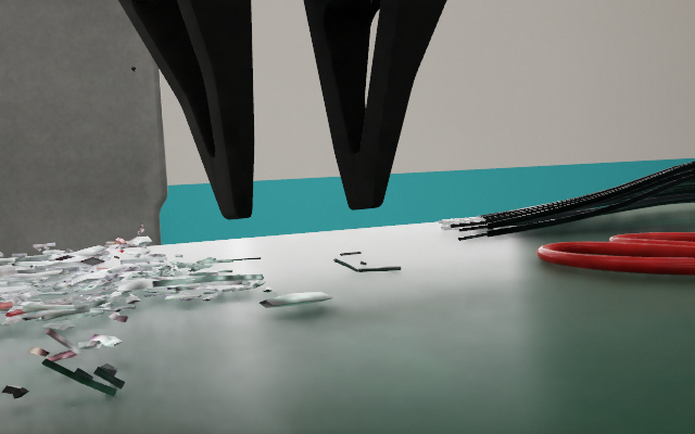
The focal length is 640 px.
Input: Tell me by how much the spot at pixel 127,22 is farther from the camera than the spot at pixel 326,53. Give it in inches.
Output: 16.3
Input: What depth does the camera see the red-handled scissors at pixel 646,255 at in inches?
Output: 8.4
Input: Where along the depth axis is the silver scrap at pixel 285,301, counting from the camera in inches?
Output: 6.2
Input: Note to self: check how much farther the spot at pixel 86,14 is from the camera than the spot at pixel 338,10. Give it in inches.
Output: 15.7
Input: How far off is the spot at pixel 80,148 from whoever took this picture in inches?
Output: 23.2
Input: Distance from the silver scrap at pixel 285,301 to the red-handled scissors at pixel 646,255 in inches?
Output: 5.1
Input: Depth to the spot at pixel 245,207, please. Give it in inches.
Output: 5.7
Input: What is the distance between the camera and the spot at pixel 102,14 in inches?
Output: 23.3
